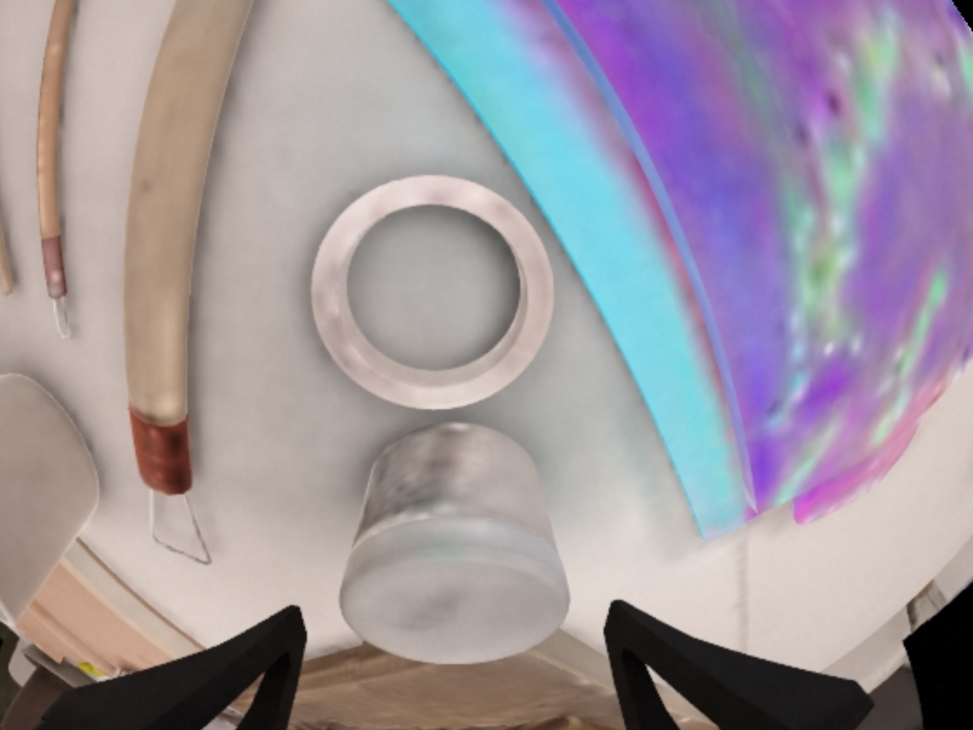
Image-frame vertical shift to point the fingers at pixel x=127, y=290 = up
vertical error from the tool axis to the small silver jar located at x=430, y=458, wrist view (cm) = up by 4.7
tool tip to pixel x=505, y=51 along axis (cm) = 0.9
jaw alignment to pixel x=843, y=401 (cm) = right by 15.1 / up by 5.7
